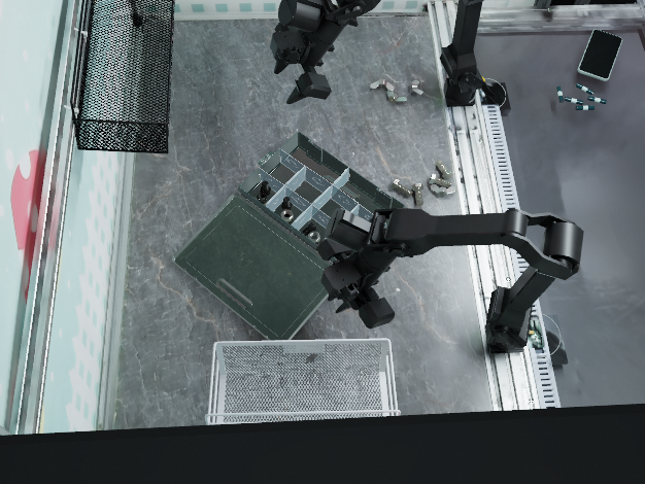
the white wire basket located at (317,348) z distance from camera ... 3.6 feet
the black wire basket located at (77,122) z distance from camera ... 4.0 feet
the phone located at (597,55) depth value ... 6.2 feet
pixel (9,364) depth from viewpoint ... 3.4 feet
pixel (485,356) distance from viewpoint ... 4.9 feet
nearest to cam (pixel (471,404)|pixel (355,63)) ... pixel (471,404)
